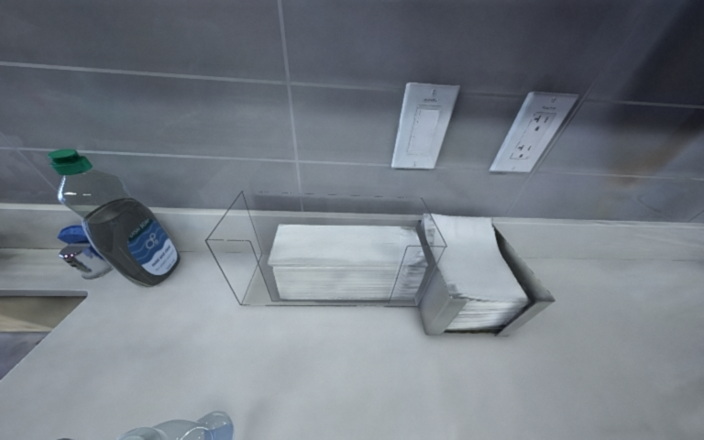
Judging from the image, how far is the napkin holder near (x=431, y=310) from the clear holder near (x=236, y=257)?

28.6 cm

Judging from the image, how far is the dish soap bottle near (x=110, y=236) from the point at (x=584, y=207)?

79.8 cm

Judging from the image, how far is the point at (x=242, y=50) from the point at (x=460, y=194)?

38.2 cm

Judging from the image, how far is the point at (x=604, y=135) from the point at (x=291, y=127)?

47.1 cm

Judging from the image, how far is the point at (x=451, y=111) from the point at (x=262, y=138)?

26.9 cm

